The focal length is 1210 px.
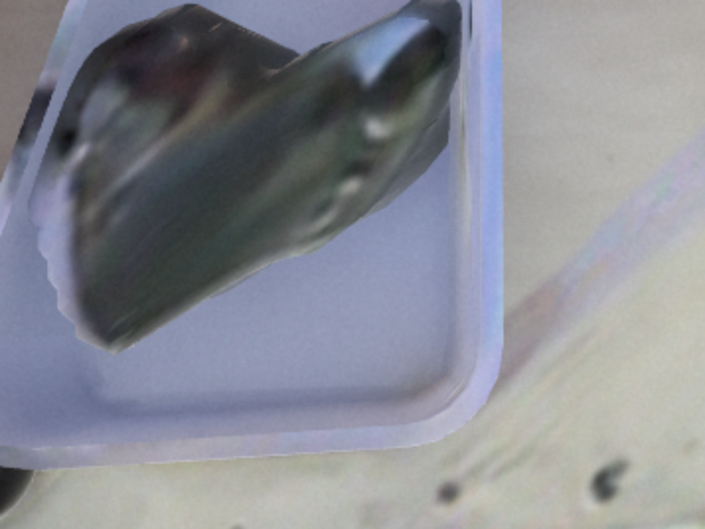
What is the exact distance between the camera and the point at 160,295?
1.022 feet

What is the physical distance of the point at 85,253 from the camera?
1.020ft

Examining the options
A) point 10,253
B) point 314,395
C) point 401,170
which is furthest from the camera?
point 314,395

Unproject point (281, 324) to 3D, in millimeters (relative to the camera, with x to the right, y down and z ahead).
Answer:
(-21, 18, 366)

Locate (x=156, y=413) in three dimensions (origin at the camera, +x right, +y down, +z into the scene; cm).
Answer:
(-5.8, 4.4, 36.1)

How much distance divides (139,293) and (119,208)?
23 millimetres

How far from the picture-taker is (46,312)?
34.3 cm

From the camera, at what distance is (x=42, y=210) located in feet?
1.031

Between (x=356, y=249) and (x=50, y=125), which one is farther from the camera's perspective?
(x=356, y=249)

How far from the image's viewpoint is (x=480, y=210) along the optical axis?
0.981ft

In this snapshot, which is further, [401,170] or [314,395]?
[314,395]

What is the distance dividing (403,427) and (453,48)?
108 mm

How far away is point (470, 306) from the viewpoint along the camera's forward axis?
1.041 feet

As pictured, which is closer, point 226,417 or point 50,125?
point 50,125

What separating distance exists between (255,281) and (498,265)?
100 mm

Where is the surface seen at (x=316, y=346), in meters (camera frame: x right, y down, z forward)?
(-0.011, 0.025, 0.364)

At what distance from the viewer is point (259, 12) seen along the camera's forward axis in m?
0.385

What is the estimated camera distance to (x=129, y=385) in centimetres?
36.7

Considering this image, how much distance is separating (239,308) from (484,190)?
103mm

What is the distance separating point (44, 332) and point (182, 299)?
55mm

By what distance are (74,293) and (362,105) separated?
0.091 m

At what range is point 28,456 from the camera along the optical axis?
29.6cm

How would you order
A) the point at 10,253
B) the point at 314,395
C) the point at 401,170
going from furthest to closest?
the point at 314,395 > the point at 401,170 > the point at 10,253
